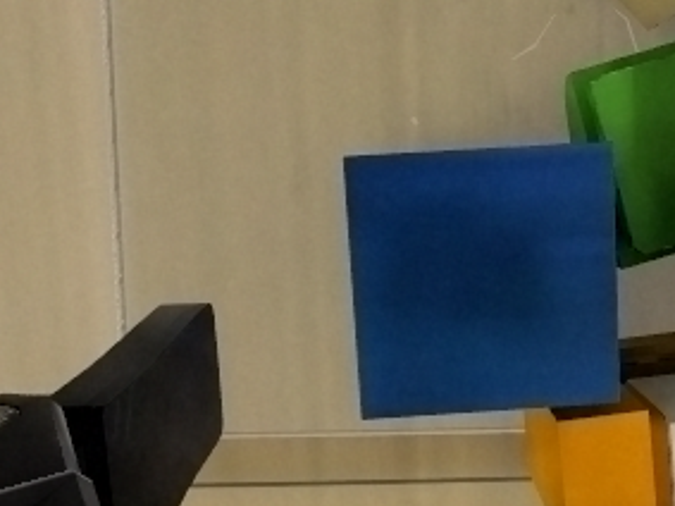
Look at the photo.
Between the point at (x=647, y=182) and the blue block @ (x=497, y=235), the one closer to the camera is the blue block @ (x=497, y=235).
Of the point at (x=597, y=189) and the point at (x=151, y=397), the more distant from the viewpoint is the point at (x=597, y=189).
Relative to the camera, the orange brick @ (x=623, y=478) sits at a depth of 5.8 in.
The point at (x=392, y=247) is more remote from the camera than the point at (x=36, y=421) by 2.9 in.
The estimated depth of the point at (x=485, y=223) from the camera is 5.5 in.
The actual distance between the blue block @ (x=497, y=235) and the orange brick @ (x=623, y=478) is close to 2.3 in.
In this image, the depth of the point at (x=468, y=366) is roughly 5.7 in.
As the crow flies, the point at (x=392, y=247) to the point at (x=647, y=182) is 2.6 in.
